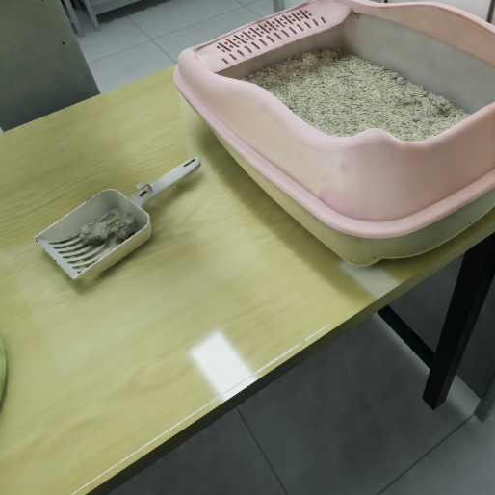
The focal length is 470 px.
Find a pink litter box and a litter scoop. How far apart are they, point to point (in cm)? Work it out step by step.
Pink litter box: pixel (455, 55), depth ≈ 61.5 cm
Litter scoop: pixel (94, 205), depth ≈ 60.3 cm
Gap in the image plane ≈ 50.8 cm
Depth gap = 61.5 - 60.3 = 1.2 cm
Distance = √(gap in the image plane² + depth gap²) = √(50.8² + 1.2²) = 50.8 cm
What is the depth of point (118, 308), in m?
0.52
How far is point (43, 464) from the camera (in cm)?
41.1
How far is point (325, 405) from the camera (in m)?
1.17
